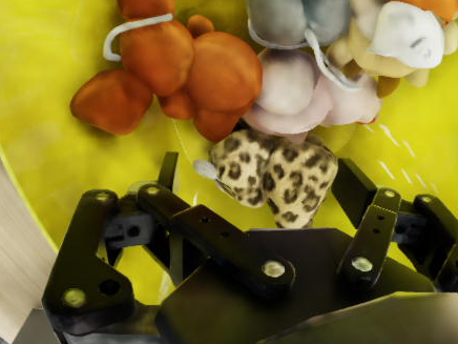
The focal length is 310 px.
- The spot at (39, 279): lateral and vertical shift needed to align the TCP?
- Left: 18.0 cm / down: 12.9 cm
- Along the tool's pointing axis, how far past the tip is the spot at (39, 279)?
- 1.7 cm
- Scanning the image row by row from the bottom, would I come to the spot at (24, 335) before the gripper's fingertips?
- Yes
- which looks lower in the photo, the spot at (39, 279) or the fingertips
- The spot at (39, 279)
